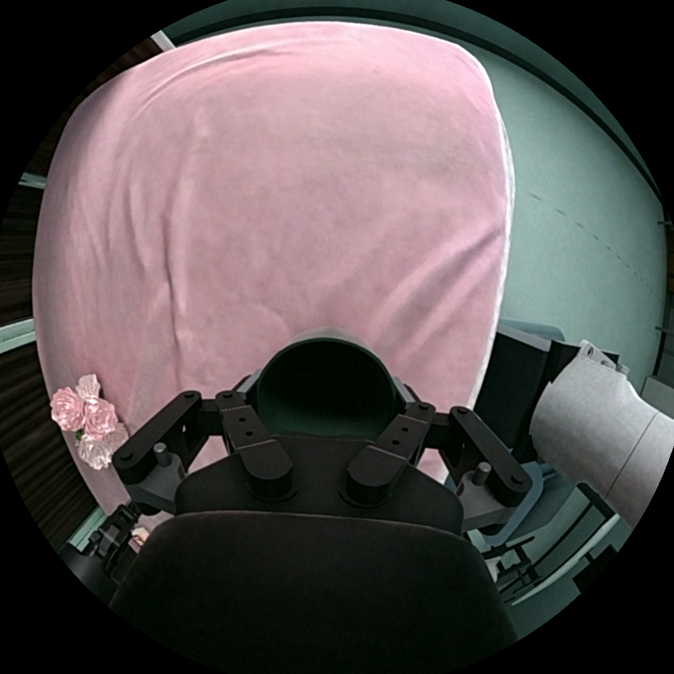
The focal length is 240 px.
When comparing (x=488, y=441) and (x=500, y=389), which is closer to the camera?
(x=488, y=441)

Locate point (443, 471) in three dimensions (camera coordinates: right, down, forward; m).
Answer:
(0.132, 0.168, 0.252)

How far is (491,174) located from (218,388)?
0.350 metres

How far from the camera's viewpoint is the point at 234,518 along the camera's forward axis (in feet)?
0.077

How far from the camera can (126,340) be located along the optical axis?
0.684 ft

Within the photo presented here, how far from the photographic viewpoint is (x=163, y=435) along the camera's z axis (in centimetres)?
6.6

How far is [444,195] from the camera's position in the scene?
0.180m

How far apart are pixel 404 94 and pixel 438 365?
281 mm

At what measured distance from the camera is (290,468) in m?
0.054

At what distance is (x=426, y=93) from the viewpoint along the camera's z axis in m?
0.150

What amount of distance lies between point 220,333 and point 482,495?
22.2 centimetres

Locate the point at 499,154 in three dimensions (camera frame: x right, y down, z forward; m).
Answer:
(0.172, -0.192, 0.164)

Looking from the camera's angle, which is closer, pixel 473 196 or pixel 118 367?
pixel 473 196

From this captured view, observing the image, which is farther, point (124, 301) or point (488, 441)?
point (124, 301)

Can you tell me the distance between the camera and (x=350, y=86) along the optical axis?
151 millimetres

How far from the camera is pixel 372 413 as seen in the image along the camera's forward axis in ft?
0.495

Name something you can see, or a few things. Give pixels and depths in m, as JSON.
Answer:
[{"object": "pink artificial flower bouquet", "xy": [101, 426], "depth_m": 0.185}]

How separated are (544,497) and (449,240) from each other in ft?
1.499
